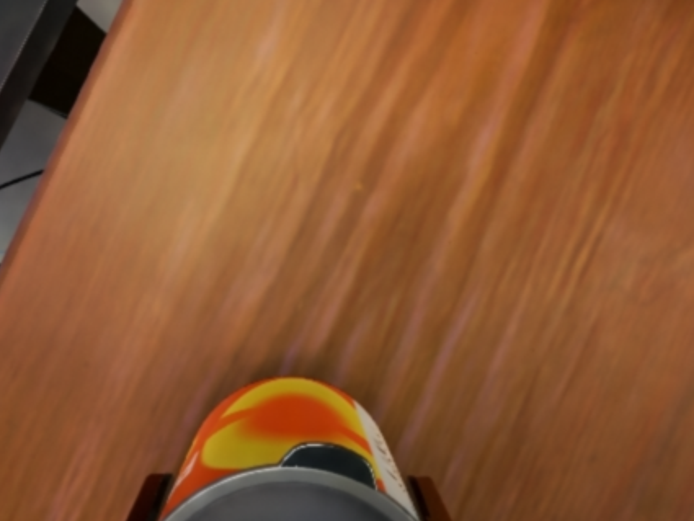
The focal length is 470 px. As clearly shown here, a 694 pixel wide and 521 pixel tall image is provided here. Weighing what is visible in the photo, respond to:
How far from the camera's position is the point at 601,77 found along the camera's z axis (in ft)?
0.580

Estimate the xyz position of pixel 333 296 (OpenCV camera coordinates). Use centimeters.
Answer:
(-0.6, 1.2, 17.1)

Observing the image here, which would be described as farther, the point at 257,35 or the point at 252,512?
the point at 257,35

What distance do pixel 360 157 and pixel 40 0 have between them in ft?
0.441

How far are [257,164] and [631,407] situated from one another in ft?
0.524

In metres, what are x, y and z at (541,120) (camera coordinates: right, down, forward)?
(0.069, -0.051, 0.175)

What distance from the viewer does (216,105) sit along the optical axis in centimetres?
16.1

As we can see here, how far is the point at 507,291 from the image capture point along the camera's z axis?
178mm

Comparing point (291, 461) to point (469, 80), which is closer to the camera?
point (291, 461)

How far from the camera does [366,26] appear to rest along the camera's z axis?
6.51 inches

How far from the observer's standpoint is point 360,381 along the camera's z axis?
0.174 m

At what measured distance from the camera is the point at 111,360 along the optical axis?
0.163 m

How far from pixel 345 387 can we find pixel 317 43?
0.125 metres

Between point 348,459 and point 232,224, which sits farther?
point 232,224

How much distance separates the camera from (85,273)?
160 mm

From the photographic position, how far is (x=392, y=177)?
0.171 m

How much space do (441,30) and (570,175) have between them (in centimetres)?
7.0

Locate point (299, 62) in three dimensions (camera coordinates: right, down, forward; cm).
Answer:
(-1.8, -7.2, 16.3)

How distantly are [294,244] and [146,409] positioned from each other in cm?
8.0

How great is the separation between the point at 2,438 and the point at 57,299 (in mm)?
53

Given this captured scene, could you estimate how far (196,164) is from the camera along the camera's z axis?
162mm
